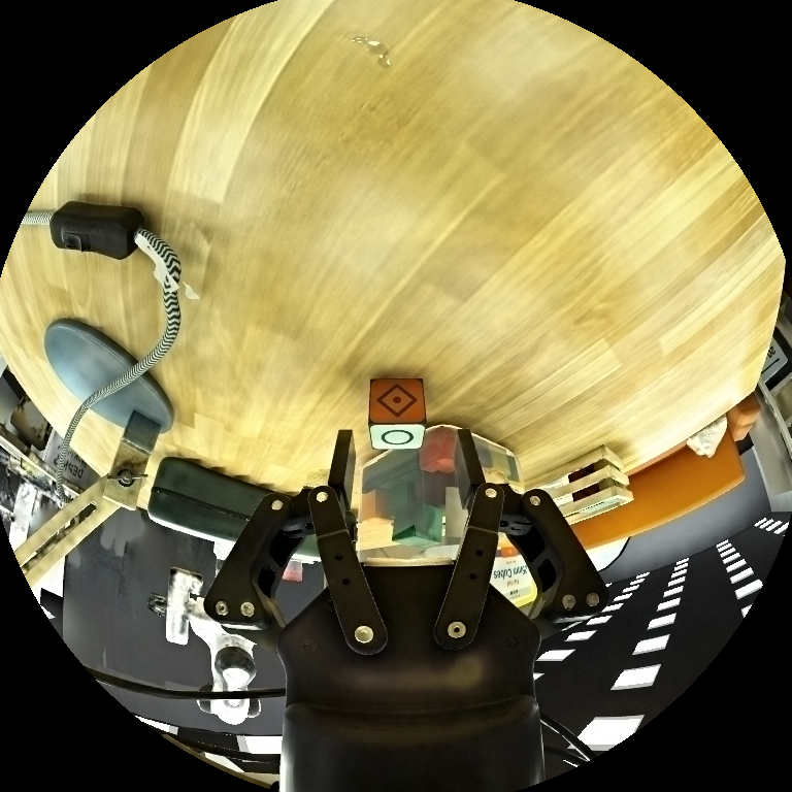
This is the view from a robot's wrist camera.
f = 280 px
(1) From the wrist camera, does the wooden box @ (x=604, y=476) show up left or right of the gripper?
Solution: right
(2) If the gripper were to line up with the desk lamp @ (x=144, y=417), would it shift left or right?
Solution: left
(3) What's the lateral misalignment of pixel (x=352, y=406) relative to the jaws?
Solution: left by 0.033 m
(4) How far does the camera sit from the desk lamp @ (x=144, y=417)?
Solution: 0.172 m
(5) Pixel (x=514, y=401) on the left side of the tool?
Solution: no
